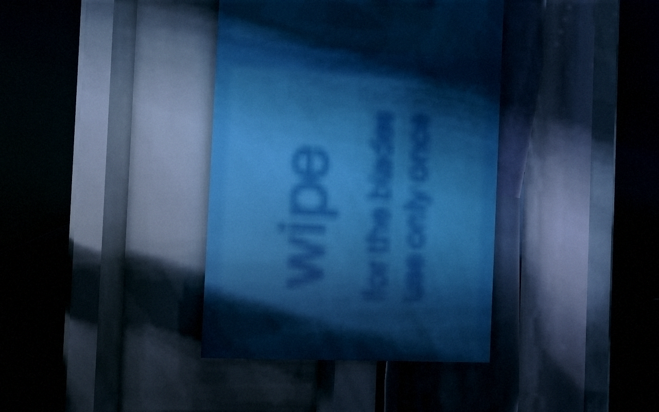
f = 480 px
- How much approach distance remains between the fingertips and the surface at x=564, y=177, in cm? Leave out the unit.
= 1.0
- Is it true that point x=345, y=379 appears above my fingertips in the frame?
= no
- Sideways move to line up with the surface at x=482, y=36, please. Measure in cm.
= right by 2.3
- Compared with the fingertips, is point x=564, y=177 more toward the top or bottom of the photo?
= top
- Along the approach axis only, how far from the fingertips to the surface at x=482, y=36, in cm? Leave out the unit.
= 1.8
